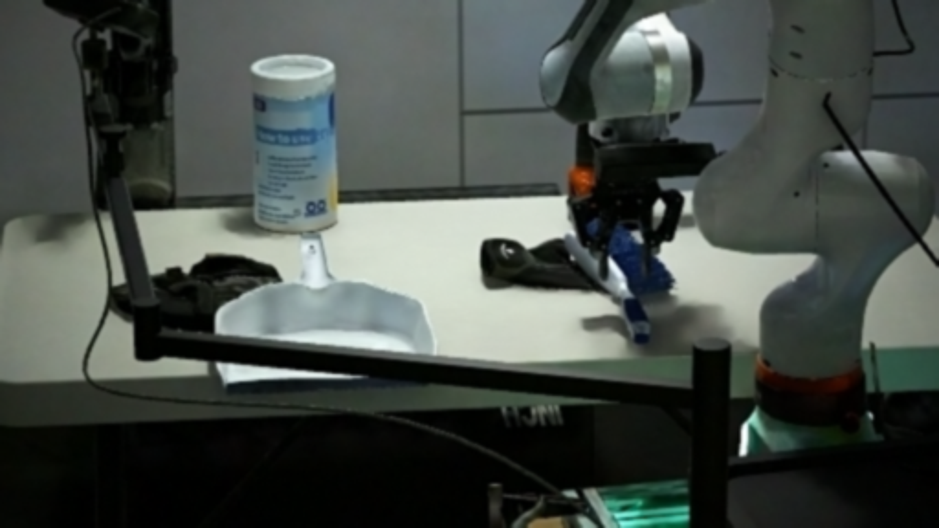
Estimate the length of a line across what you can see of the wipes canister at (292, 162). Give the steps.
Actual size ~ 10.6 cm
Endpoints: (253, 163), (335, 161)
Apparent size = sqrt((335 - 253)**2 + (163 - 161)**2) = 82 px
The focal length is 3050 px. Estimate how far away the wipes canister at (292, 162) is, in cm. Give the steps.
Depth = focal length * actual size / apparent size = 3050 * 10.6 / 82 = 394.3 cm
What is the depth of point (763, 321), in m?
3.291
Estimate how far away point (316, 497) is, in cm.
480.4
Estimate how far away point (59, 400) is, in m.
3.471
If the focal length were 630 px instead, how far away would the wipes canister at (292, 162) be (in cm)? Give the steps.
Depth = focal length * actual size / apparent size = 630 * 10.6 / 82 = 81.4 cm
